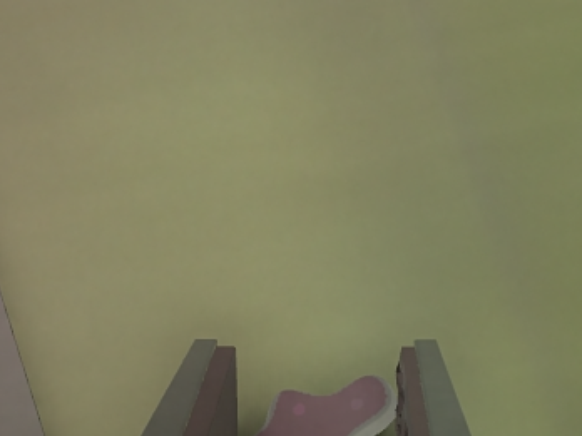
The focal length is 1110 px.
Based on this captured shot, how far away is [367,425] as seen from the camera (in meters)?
0.17

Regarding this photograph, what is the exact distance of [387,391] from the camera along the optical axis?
17.6 cm

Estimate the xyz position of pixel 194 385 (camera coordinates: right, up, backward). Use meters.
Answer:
(-0.013, -0.023, -0.152)

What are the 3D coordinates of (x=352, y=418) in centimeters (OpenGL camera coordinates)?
(1.0, -3.1, -17.5)

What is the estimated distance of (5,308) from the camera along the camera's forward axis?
206mm

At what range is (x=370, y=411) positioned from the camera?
0.574 feet

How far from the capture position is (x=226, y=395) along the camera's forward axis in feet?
0.51

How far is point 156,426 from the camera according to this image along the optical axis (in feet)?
0.45

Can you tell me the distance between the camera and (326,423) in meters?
0.17

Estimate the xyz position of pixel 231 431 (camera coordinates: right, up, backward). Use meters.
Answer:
(-0.009, -0.031, -0.163)

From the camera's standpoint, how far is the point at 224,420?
15.5cm

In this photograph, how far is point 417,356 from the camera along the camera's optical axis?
162mm
